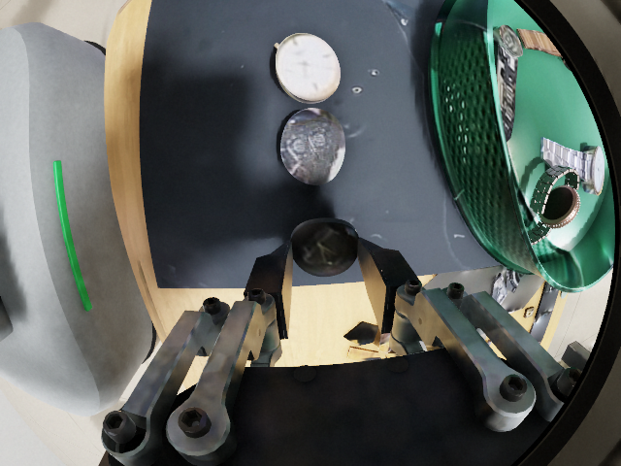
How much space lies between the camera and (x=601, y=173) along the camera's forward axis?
0.454ft

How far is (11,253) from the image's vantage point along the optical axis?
143 mm

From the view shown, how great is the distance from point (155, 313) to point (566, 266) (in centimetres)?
34.7

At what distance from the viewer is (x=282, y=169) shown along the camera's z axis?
15.1 cm

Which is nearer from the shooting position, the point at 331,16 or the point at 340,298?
the point at 331,16

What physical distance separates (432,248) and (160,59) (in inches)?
8.57

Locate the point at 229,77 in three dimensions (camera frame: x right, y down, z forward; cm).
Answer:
(-4.7, -9.1, 13.4)

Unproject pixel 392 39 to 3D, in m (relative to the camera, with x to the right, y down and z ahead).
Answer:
(0.051, -0.120, 0.131)

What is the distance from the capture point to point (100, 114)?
22.8cm

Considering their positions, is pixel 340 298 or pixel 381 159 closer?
pixel 381 159

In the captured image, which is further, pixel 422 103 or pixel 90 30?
pixel 90 30

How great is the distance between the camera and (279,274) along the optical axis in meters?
0.093

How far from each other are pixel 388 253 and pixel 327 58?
106 mm

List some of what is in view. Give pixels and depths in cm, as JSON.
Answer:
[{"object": "dark round watch", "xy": [317, 253], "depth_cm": 13.5}, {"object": "silver watch", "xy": [585, 168], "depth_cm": 14.4}, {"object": "dark scrap", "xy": [365, 329], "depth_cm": 18.3}, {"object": "beaded-bezel watch", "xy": [553, 210], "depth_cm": 14.1}]

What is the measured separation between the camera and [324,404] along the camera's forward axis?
0.042 m

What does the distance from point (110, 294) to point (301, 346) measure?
9.60 inches

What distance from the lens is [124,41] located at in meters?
0.121

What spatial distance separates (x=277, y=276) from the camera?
0.300 ft
